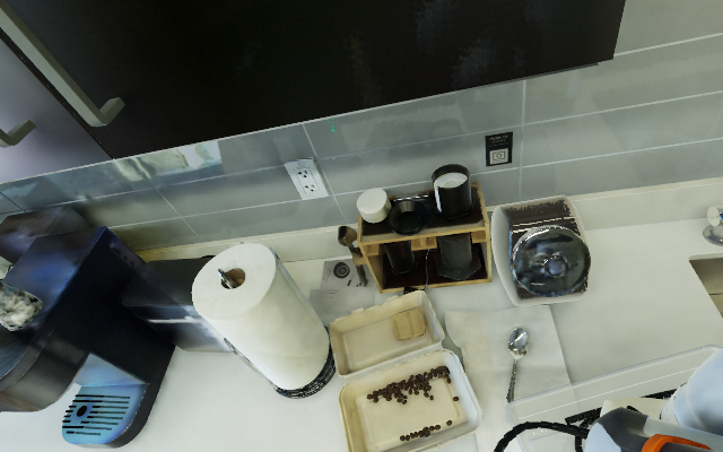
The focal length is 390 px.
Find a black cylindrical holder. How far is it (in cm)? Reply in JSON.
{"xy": [451, 202], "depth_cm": 72.0}
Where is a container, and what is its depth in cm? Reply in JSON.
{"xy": [391, 361], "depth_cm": 75.8}
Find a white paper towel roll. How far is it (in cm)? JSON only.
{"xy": [287, 339], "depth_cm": 66.6}
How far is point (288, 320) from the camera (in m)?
0.653
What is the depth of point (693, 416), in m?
0.380
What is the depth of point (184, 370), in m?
0.921
